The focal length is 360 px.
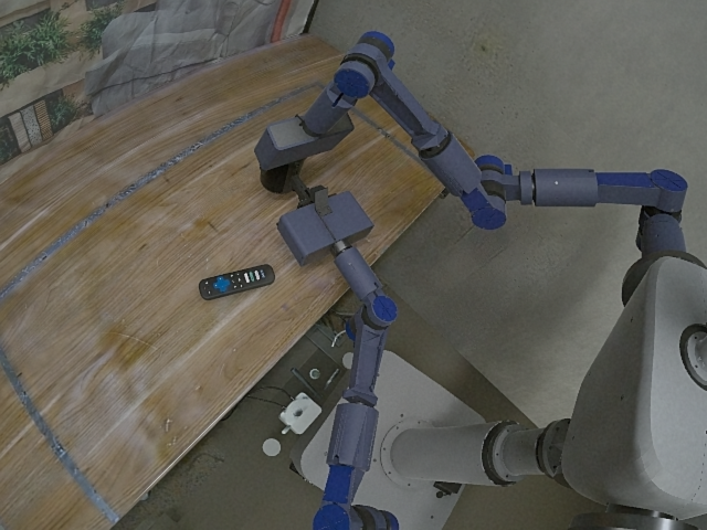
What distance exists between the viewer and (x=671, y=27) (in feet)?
1.531

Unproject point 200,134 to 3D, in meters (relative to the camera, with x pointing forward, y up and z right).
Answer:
(0.765, 0.309, -0.362)

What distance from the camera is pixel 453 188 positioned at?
21.69 inches

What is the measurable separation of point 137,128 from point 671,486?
1.095 metres

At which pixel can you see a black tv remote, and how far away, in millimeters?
[266, 278], 641 millimeters

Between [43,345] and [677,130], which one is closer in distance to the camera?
[43,345]

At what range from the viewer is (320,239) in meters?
0.591

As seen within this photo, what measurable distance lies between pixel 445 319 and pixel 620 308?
81.0 centimetres

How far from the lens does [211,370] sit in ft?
1.827

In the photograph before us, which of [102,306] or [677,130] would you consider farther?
[677,130]

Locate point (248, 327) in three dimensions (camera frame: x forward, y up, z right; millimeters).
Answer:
(611, -110, -185)

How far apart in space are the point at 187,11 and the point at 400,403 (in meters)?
1.356

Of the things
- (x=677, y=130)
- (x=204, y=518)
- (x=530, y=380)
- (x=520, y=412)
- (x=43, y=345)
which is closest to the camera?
(x=43, y=345)

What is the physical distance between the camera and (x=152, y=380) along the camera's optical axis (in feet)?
1.691

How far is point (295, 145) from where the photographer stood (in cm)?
52.0

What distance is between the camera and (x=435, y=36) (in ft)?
2.913

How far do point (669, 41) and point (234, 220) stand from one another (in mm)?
1083

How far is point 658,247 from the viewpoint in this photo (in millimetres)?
451
